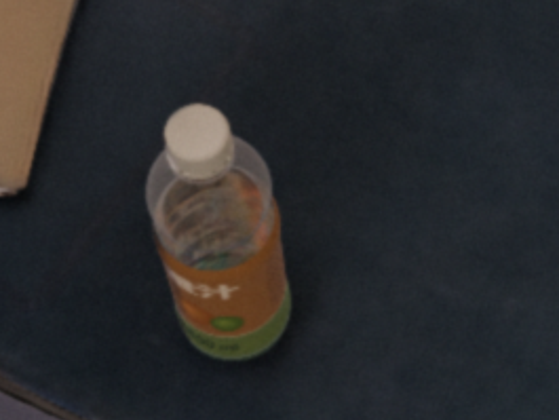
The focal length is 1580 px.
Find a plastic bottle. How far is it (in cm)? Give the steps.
Pixel: (226, 214)
Opposite edges: (164, 263), (280, 239)
Size in the image = √((280 − 164)² + (263 − 239)²) = 118 px
Physical size ≈ 5.8 cm
Depth = focal length × physical size ÷ size in the image = 1580 × 5.8 ÷ 118 = 77.7 cm
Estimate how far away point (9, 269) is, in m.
0.916
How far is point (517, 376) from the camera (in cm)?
87.4
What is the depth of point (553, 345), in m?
0.881
